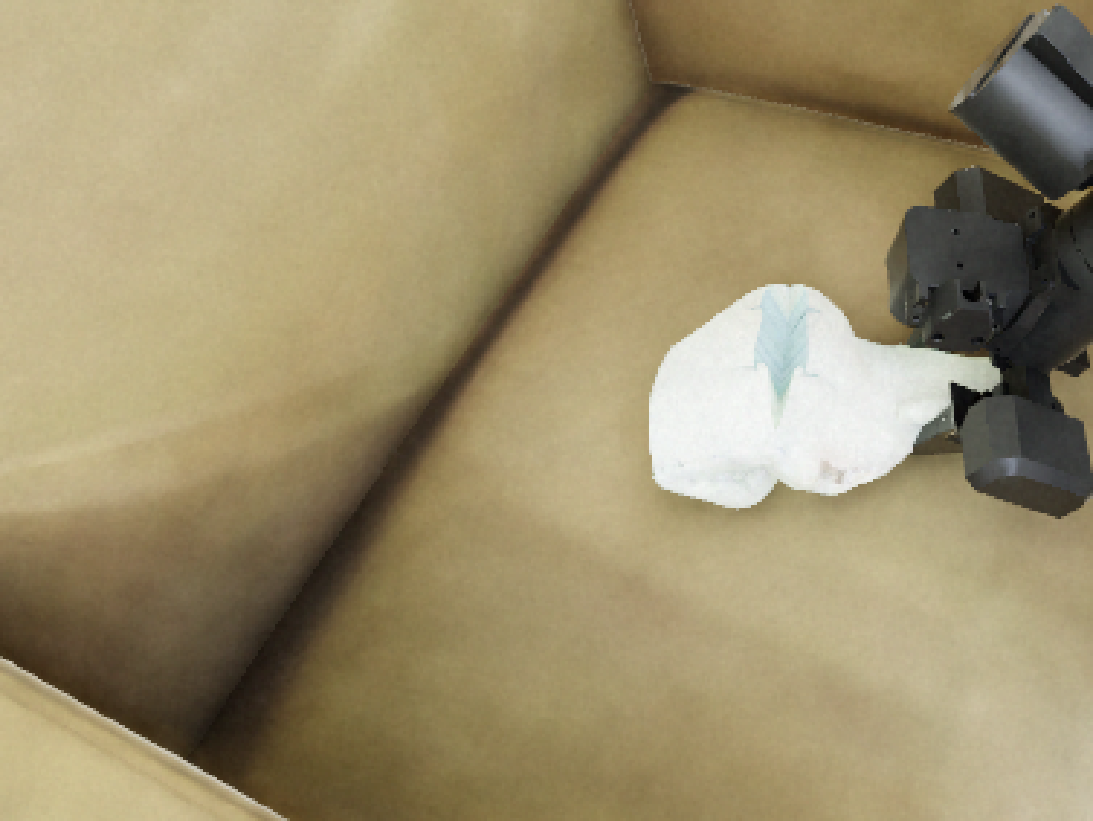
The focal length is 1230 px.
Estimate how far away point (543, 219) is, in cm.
81.7
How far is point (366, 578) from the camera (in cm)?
70.3
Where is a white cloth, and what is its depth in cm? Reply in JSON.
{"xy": [830, 427], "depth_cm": 61.5}
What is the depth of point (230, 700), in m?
0.699
